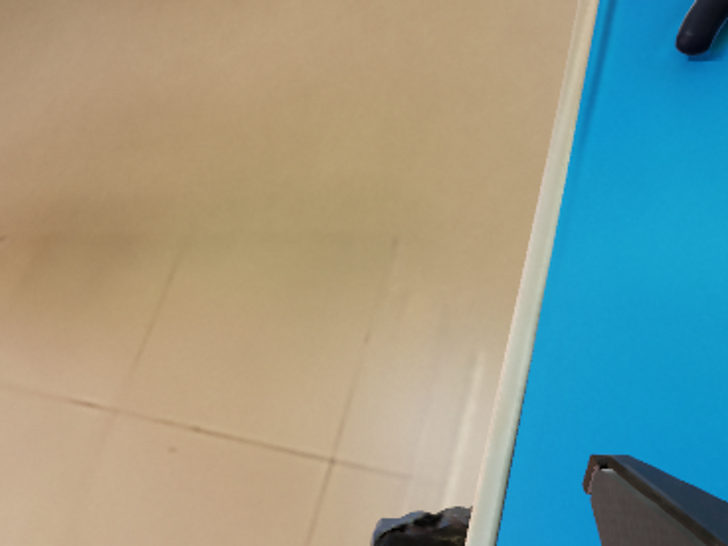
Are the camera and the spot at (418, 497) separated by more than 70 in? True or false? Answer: False.
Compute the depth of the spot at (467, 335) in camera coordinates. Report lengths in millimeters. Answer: About 1103 mm.
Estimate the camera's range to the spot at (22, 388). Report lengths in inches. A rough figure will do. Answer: About 60 in.
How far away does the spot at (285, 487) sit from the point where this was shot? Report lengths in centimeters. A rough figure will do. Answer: About 112 cm.
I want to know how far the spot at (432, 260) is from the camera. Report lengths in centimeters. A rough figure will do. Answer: About 120 cm.
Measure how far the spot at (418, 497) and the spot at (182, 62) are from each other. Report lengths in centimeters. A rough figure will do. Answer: About 134 cm.
